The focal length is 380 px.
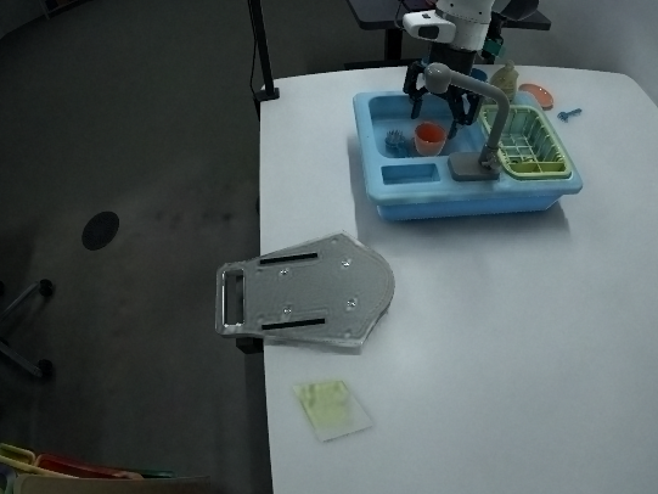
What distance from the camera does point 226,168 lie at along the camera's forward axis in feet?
5.372

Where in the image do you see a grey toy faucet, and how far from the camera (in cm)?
(456,163), 55.9 cm

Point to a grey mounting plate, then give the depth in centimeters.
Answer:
[333,279], 57.7 centimeters

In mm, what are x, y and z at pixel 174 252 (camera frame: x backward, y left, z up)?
(-1423, 617, -24)

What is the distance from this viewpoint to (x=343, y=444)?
1.537 ft

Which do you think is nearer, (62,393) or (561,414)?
(561,414)

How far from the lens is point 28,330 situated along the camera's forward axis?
126.1 cm

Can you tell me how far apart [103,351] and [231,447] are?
61.8 cm

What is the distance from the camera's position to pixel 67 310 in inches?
51.40

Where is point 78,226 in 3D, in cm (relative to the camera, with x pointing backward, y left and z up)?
(-153.1, 119.9, 9.0)

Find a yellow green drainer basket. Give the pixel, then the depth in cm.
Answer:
[556,164], 56.9 cm

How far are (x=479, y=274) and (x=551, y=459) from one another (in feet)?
1.051

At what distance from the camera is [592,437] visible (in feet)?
1.406

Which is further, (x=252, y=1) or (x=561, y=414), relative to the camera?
(x=252, y=1)

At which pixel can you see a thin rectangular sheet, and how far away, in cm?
[332,408], 49.4 cm

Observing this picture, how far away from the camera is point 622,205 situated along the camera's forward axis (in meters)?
0.638

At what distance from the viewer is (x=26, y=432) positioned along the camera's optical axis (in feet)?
3.377

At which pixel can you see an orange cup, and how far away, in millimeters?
(425, 145), 639 millimeters

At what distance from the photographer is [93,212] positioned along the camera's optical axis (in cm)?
157.0

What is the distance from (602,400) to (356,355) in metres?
0.411

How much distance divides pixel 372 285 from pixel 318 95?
1.676 feet

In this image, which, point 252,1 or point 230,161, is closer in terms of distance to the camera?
point 252,1
